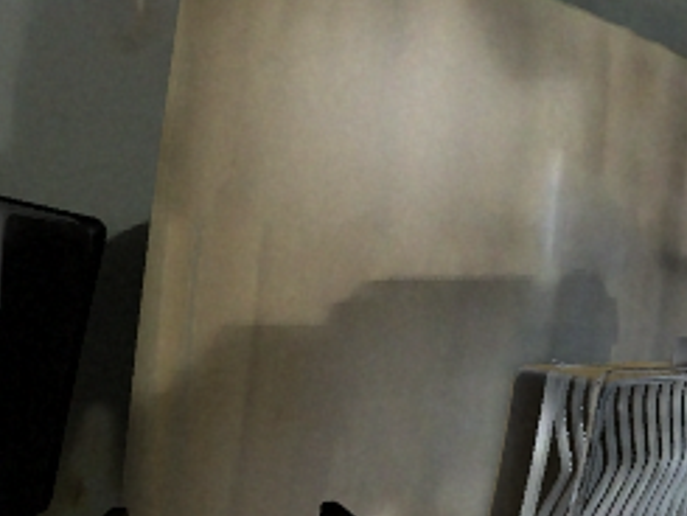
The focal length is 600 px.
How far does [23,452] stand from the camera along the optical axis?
0.701m

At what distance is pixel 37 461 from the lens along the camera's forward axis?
71.8 centimetres

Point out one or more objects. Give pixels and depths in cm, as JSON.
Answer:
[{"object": "clear plastic container", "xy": [649, 452], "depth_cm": 17.1}]

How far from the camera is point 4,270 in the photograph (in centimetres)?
68.3

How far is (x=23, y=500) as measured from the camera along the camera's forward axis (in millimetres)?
706

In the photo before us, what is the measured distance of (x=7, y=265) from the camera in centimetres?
68.4

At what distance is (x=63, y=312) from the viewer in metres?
0.716

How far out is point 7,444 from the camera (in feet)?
2.250

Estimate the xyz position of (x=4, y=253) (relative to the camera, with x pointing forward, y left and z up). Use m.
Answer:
(0.682, 0.433, 0.006)

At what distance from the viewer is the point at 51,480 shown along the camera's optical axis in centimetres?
80.3
